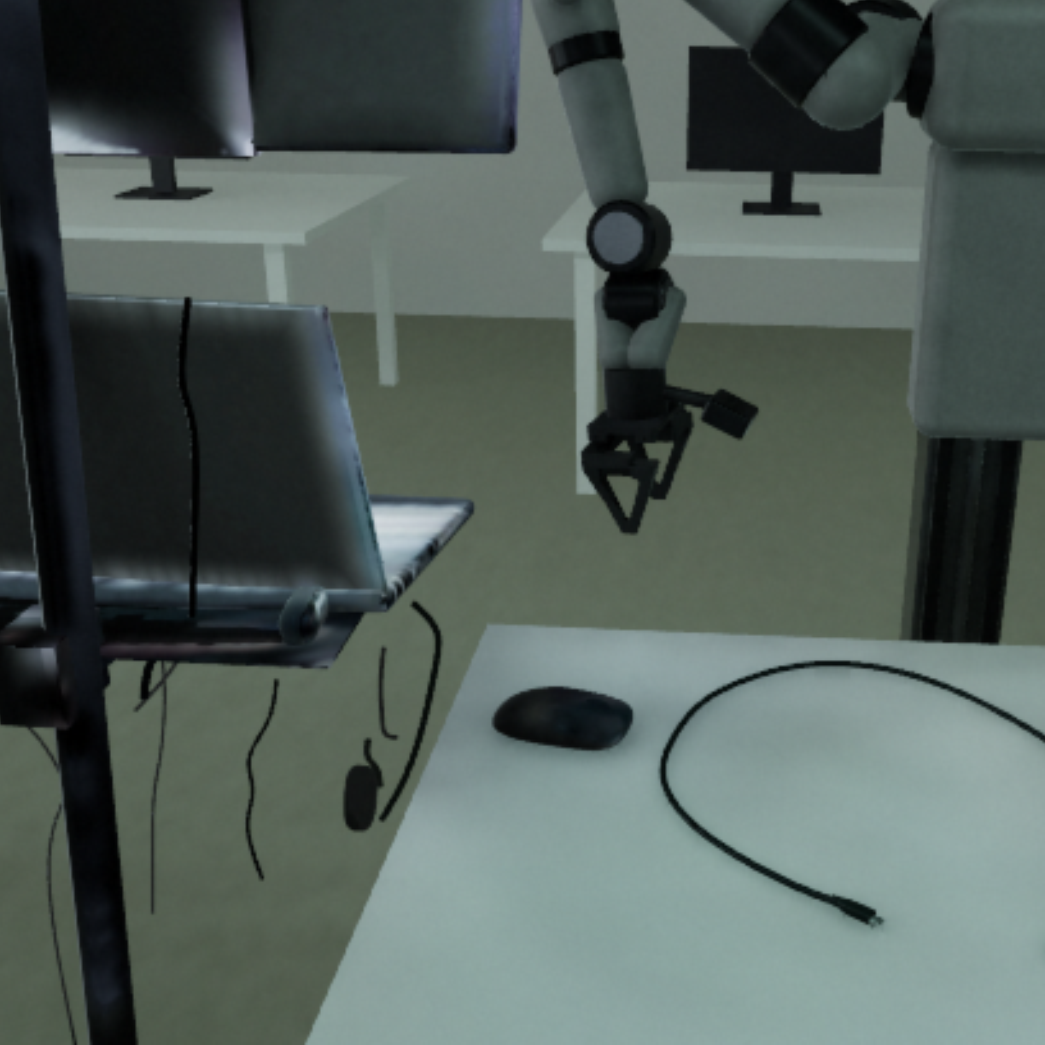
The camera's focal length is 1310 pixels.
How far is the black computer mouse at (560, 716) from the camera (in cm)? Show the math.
Real span ~ 11.1 cm
Endpoints: (497, 709), (629, 725)
Span in pixels = sqrt((629 - 497)**2 + (725 - 709)**2) = 133 px
Distance from the camera = focal length * real span / span in pixels = 1310 * 11.1 / 133 = 109.3 cm
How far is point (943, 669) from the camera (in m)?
1.202
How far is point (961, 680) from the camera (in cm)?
118.4
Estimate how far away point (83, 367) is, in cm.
89.3
